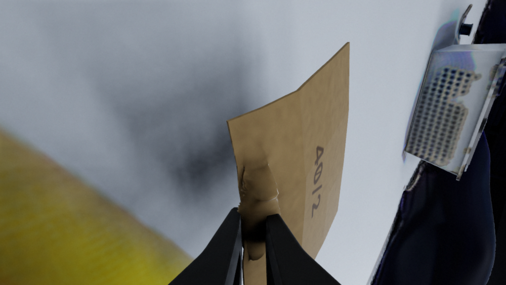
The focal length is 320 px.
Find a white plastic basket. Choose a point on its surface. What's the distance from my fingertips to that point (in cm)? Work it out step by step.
Where the fingertips would meet: pixel (253, 220), depth ≈ 11.6 cm
White plastic basket: pixel (443, 145), depth ≈ 64.5 cm
Ahead = object depth - fingertip depth = 64.5 - 11.6 = 52.9 cm
Right of the fingertips ≈ 38.5 cm
Down from the fingertips ≈ -2.3 cm
Straight-line distance = sqrt(ahead^2 + right^2 + down^2) = sqrt(52.9^2 + 38.5^2 + (-2.3)^2) = 65.5 cm
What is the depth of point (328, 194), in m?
0.166
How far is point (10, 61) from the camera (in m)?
0.086
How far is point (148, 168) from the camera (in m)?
0.136
